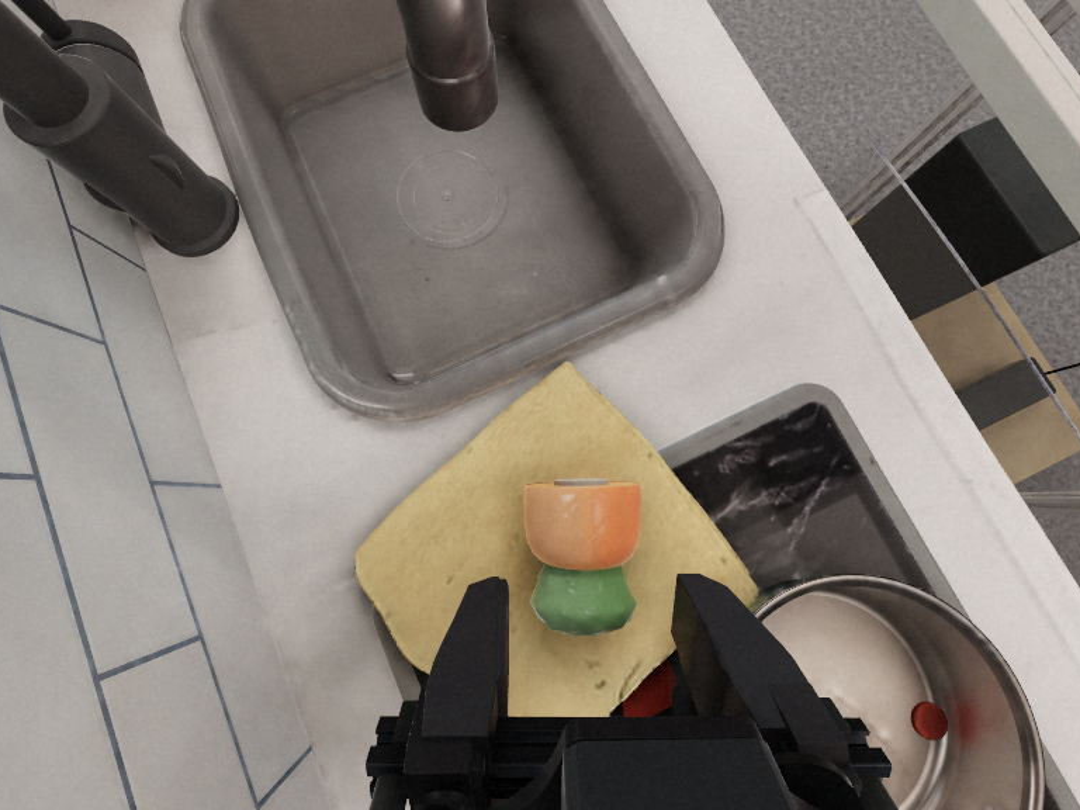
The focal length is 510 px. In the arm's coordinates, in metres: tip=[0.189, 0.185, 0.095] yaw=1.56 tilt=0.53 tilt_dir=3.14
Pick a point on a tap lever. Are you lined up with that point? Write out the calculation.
Tap lever: at (63, 37)
Going straight down, the gripper lands at: (594, 608)
Offset right in the picture ≈ -0.177 m
Offset up in the picture ≈ 0.184 m
Picture right, in the arm's axes = (cos(yaw), sin(yaw)) = (cos(1.56), sin(1.56)) = (0.011, 1.000)
Picture up, in the arm's axes = (-sin(yaw), cos(yaw)) = (-1.000, 0.011)
Move = offset right × picture right + offset up × picture up = -0.177 × (0.011, 1.000) + 0.184 × (-1.000, 0.011) = (-0.186, -0.175) m
Target = tip + move = (0.189, 0.185) + (-0.186, -0.175) = (0.003, 0.010) m
Distance to move = √((-0.186)² + (-0.175)²) = 0.255 m
Lined up (within 0.02 m)? 0.255 ≥ 0.02, so no
